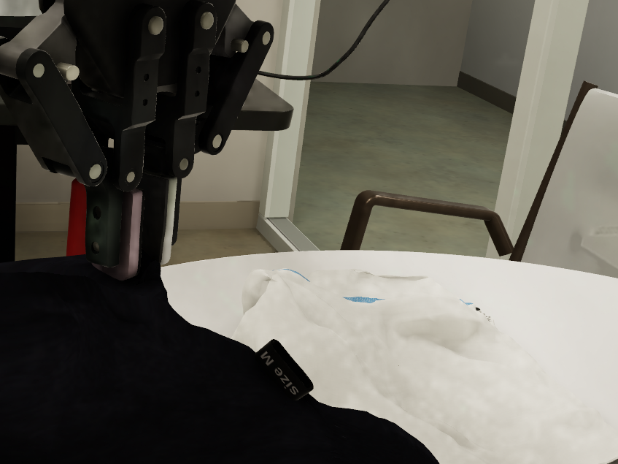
Operator: Determine whether pixel column 380, row 346 is positioned farther from the camera than pixel column 255, row 26. Write 1 for yes and 0 for no.
Robot: 1
Operator: I'd like the distance from the camera to pixel column 106, row 54.
Robot: Around 370 millimeters
Operator: how far away is pixel column 172, row 267 from the camera in this shot
Robot: Around 915 millimeters
Operator: I need to know which of pixel column 174, row 207 and pixel column 381, row 384 is farther from the camera.
Robot: Pixel column 381, row 384
Operator: Please report the distance between the lens and pixel column 160, row 303.
Robot: Around 405 millimeters
Operator: Taking depth into account, what's the distance between pixel column 174, row 207 and pixel column 106, row 54?
Robot: Around 75 millimeters
